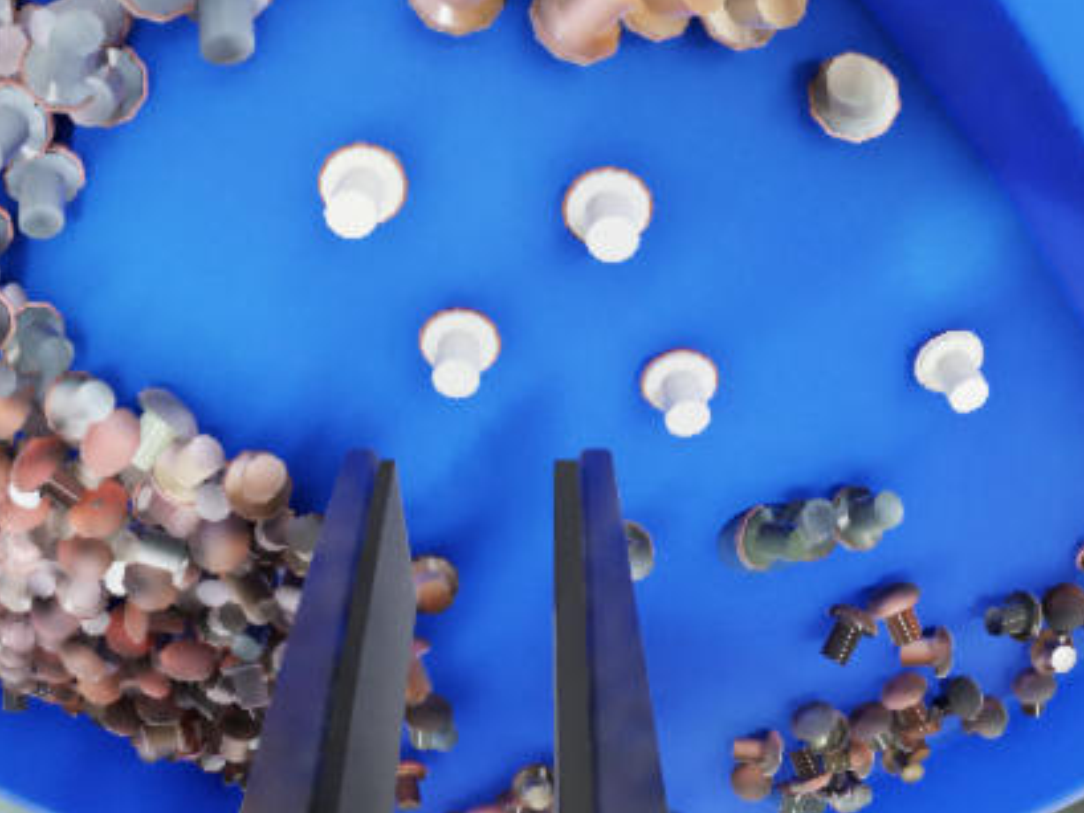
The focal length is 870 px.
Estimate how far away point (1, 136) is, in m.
0.090
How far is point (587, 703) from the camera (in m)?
0.082
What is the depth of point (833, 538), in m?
0.155
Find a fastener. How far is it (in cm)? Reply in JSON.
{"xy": [465, 353], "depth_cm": 12.4}
